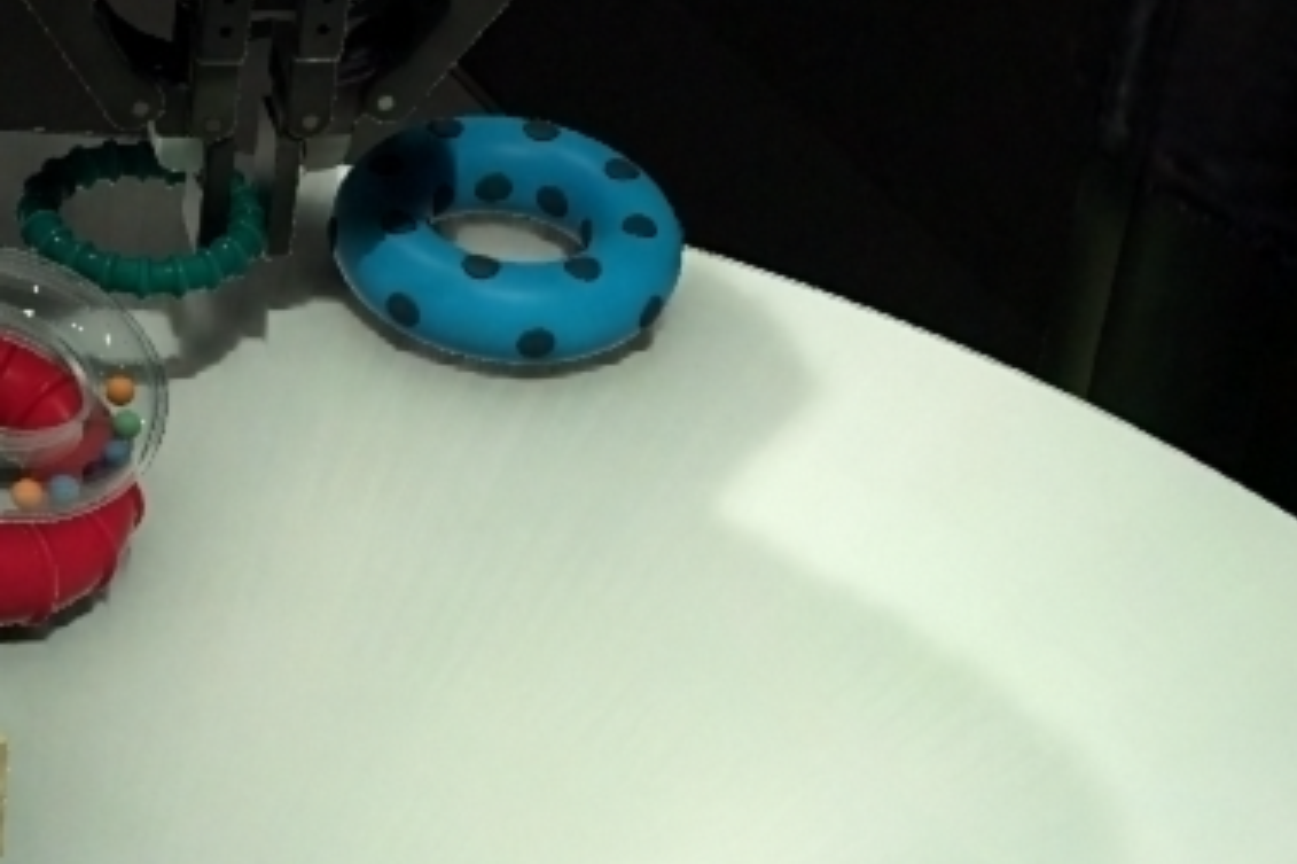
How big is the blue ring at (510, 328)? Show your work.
Actual size ≈ 9.5 cm
Opposite edges: (330, 217), (680, 261)
Size in the image = √((680 - 330)² + (261 - 217)²) = 353 px
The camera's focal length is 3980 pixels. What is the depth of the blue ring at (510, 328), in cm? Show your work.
Depth = focal length · actual size / size in the image = 3980 · 9.5 / 353 = 107.1 cm
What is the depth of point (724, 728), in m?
0.97
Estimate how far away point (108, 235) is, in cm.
108.8
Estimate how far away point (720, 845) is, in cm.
93.6
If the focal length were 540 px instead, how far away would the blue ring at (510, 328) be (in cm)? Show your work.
Depth = focal length · actual size / size in the image = 540 · 9.5 / 353 = 14.5 cm
